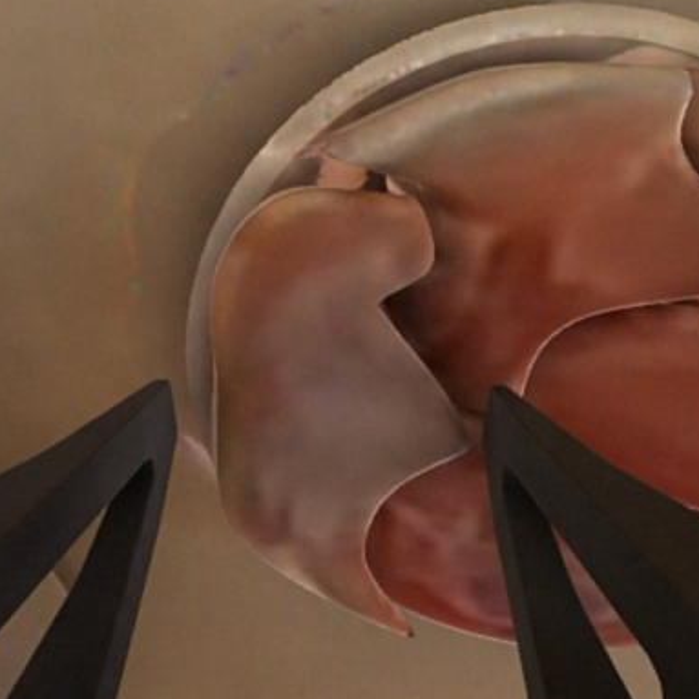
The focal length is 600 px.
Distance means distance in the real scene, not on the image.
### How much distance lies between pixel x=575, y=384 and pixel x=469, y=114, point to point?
approximately 0.062 m

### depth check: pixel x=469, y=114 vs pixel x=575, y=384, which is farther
pixel x=575, y=384

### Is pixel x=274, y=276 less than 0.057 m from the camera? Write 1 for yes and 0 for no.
0

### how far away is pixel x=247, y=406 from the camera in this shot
approximately 0.116 m

